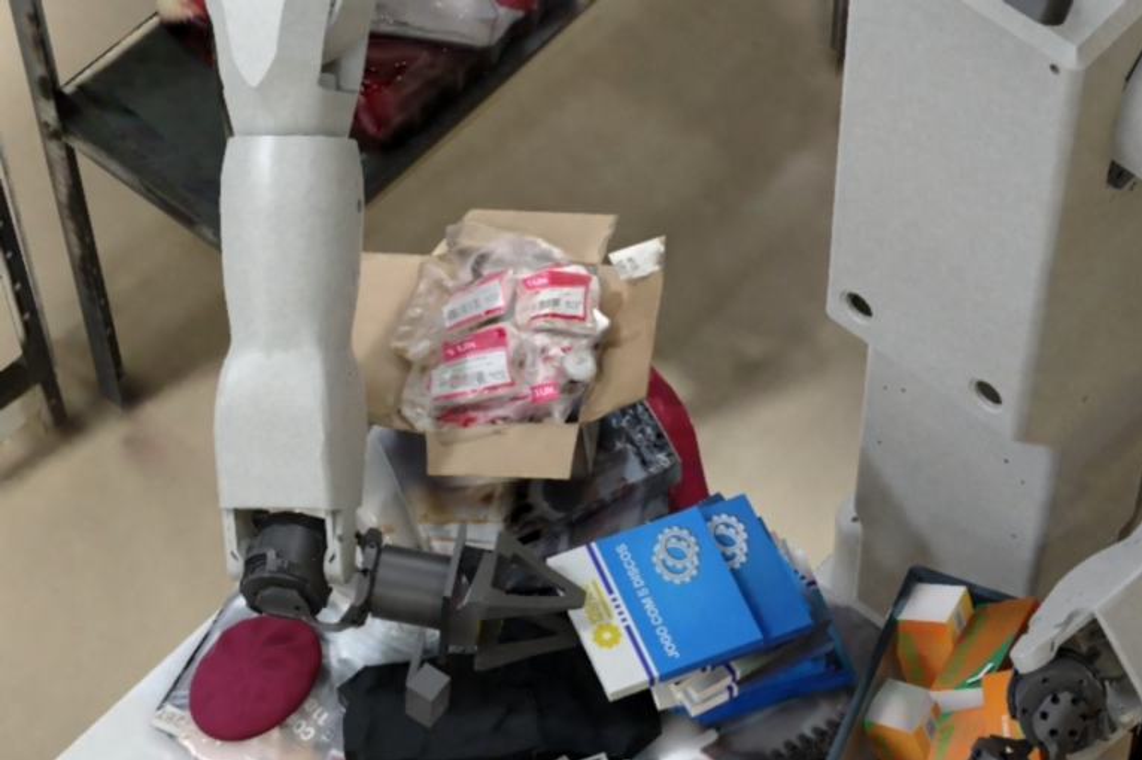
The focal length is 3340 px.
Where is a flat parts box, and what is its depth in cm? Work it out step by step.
Position in the image: (668, 619)
Opposite edges: (577, 630), (731, 574)
Span in pixels = √((731 − 577)² + (630 − 574)²) = 164 px
Physical span ≈ 12.6 cm
Distance from the camera = focal length × physical span ÷ span in pixels = 3340 × 12.6 ÷ 164 = 256.6 cm
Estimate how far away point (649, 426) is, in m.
2.65
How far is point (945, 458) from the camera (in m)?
2.63
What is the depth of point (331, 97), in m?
2.46
